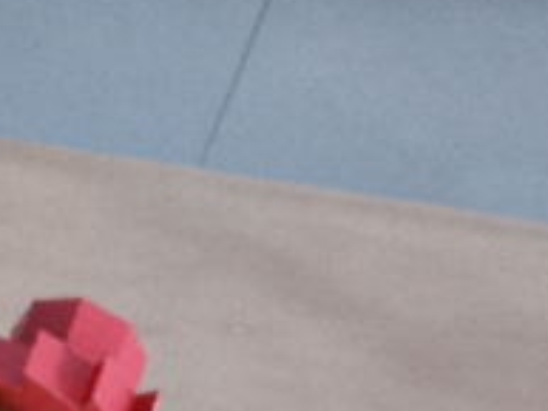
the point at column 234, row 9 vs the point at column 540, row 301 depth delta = 1.34 m
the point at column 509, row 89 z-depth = 1.71 m
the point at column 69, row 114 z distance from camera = 1.69 m
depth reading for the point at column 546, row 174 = 1.62 m
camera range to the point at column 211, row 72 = 1.74 m
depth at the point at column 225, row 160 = 1.64 m
